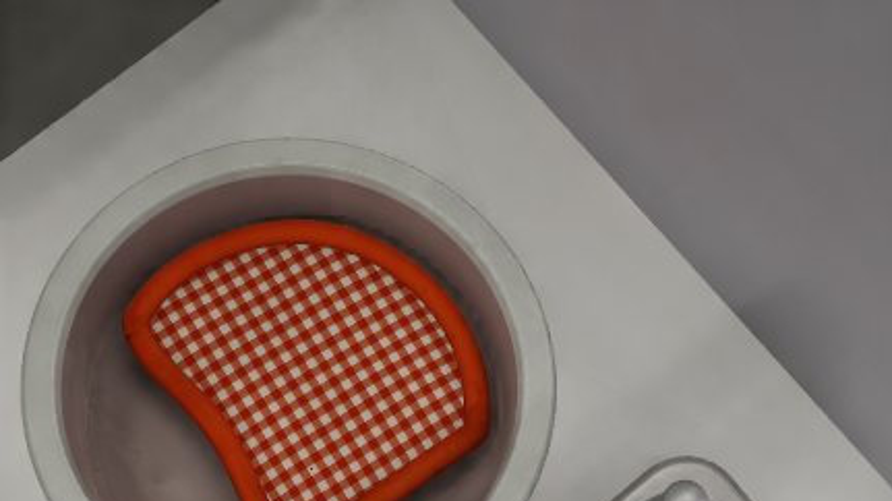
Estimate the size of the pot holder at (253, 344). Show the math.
True size ≈ 10.3 cm
Edges: (230, 230), (404, 498)
Size in the image = √((404 - 230)² + (498 - 230)²) = 320 px
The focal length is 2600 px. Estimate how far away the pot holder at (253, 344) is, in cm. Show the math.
Distance = focal length · true size / size in the image = 2600 · 10.3 / 320 = 83.7 cm
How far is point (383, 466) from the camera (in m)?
0.82
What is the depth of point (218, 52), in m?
0.83
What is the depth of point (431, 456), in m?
0.82
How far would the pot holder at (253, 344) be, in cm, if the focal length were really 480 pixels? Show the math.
Distance = focal length · true size / size in the image = 480 · 10.3 / 320 = 15.4 cm
